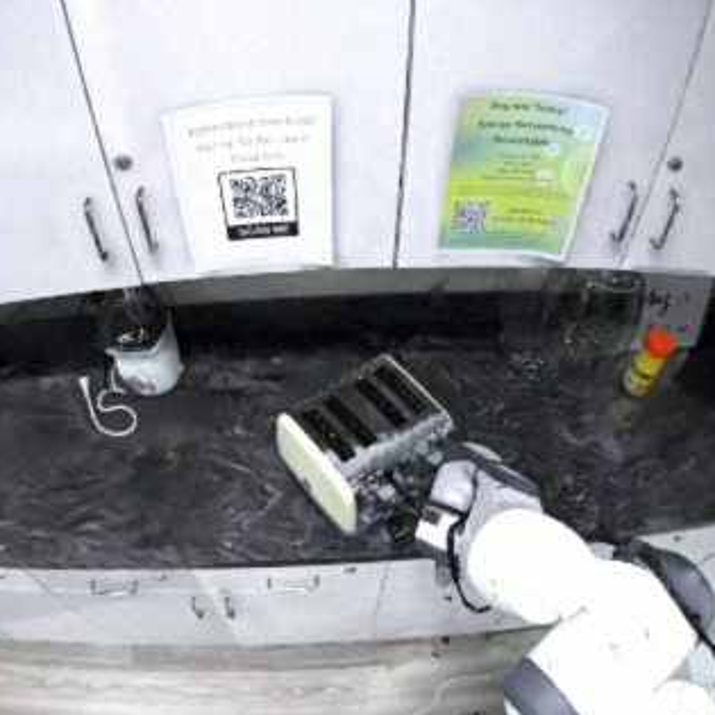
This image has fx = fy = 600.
Question: Give me the depth of the point at (278,107).
Answer: Approximately 2.3 ft

Question: Length of the straight line joining the point at (337,548) and the point at (51,362)?
Answer: Approximately 2.9 ft

Question: Compare the point at (337,548) with the point at (414,357): which one is closer to the camera?
Answer: The point at (337,548)

Question: Based on this photo, what's the distance between the point at (473,407) and the point at (19,214)?
Answer: Approximately 3.3 ft

Question: Need depth of the point at (473,407) from the camera.
Answer: Approximately 4.4 ft

Question: Estimate the distance from the camera to the point at (19,214).
Answer: Approximately 2.5 ft

